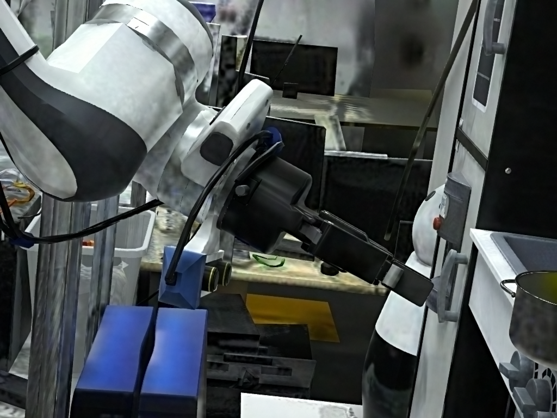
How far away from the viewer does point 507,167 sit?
Approximately 124 cm
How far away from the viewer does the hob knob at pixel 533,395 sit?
Approximately 87 cm
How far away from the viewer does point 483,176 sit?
Approximately 128 cm
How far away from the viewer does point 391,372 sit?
Approximately 169 cm
